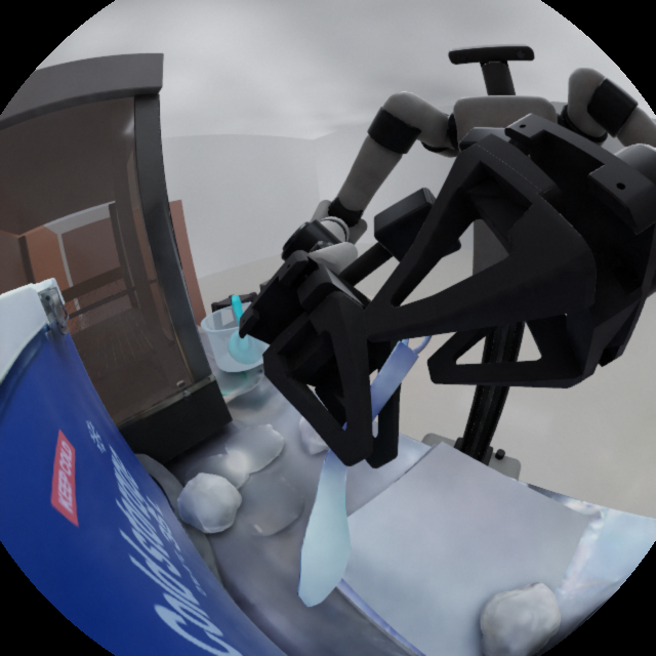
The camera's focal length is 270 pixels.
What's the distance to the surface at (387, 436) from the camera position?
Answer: ~12.2 cm
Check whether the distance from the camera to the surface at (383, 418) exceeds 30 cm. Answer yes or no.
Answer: no
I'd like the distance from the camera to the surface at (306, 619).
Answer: ~16.1 cm
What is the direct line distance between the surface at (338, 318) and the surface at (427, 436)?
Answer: ~113.5 cm
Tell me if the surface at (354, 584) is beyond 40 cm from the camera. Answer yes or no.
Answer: no
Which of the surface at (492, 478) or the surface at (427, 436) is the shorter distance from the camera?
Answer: the surface at (492, 478)
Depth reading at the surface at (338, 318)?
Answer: ~12.9 cm
